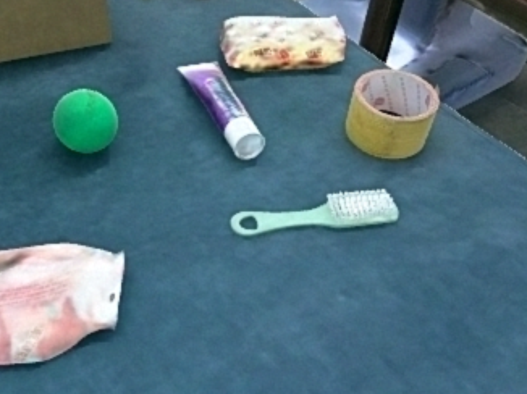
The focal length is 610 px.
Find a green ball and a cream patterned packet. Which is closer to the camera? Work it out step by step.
Green ball: pixel (80, 121), depth ≈ 58.4 cm
Cream patterned packet: pixel (243, 46), depth ≈ 73.0 cm
Comparison: 58.4 < 73.0
Answer: green ball
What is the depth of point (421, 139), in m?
0.648
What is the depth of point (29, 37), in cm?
71.1
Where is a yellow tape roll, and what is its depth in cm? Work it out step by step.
Pixel: (416, 113)
Opposite edges: (350, 100), (431, 127)
Size in the image = √((431 − 350)² + (127 − 100)²) = 85 px
Physical size ≈ 8.9 cm
Depth = focal length × physical size ÷ size in the image = 610 × 8.9 ÷ 85 = 63.9 cm
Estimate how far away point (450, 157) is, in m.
0.664
